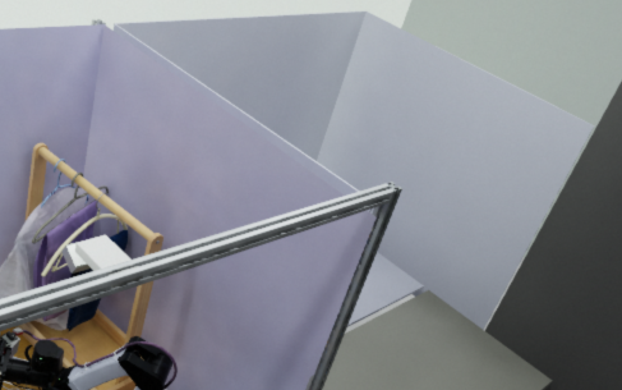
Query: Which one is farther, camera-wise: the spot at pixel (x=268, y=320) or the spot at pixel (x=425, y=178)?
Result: spot at pixel (x=425, y=178)
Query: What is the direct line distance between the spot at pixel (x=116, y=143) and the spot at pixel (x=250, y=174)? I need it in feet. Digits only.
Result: 1.9
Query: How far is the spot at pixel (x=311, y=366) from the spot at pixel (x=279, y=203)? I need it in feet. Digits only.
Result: 1.3
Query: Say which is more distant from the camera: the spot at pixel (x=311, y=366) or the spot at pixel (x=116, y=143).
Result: spot at pixel (x=116, y=143)
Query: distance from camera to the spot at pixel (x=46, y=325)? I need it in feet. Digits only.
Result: 7.3
